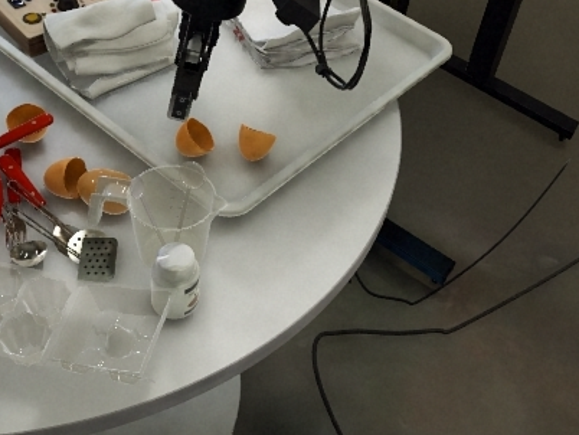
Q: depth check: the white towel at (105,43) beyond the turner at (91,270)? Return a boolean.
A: true
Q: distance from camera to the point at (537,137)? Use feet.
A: roughly 7.0 feet
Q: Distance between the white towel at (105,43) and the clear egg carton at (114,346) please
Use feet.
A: roughly 1.3 feet
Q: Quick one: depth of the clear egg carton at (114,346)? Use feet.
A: roughly 2.4 feet
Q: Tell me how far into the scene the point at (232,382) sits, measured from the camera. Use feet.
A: roughly 5.2 feet
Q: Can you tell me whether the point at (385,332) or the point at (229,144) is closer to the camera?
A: the point at (229,144)
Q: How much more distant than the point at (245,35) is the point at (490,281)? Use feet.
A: roughly 2.4 feet
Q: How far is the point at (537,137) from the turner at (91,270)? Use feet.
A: roughly 5.3 feet
